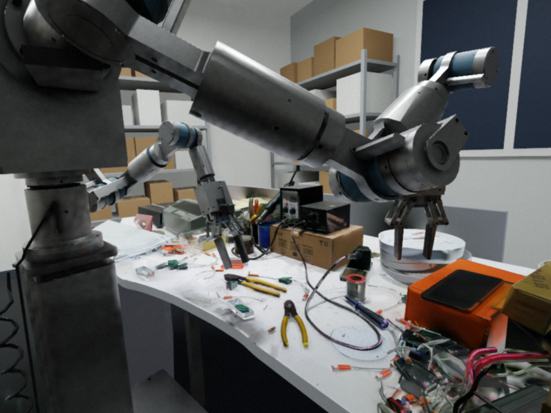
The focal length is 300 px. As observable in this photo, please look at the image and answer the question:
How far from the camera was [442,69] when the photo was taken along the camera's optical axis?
1.700 ft

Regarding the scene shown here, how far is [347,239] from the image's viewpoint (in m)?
0.917

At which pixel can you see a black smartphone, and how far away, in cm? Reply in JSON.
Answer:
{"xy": [466, 285], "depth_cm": 58.6}

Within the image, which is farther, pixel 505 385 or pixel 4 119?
pixel 505 385

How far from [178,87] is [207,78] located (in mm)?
55

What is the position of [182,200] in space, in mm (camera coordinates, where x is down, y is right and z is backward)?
(-30, -451, -1398)

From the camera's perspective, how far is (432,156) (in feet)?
0.995

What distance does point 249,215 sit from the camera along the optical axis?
3.874 feet

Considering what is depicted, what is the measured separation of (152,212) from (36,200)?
3.423 ft

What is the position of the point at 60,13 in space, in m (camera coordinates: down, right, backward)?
(-0.160, -0.178, -0.231)

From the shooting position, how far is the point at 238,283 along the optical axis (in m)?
0.795

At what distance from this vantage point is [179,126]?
72.4 cm

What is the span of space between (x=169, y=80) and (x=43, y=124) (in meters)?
0.272

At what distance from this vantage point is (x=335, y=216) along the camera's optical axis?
2.988 ft

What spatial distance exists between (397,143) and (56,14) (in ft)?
1.060

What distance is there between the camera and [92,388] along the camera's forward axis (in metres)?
0.563

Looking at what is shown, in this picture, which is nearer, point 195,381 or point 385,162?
point 385,162

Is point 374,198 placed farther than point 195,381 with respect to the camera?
No
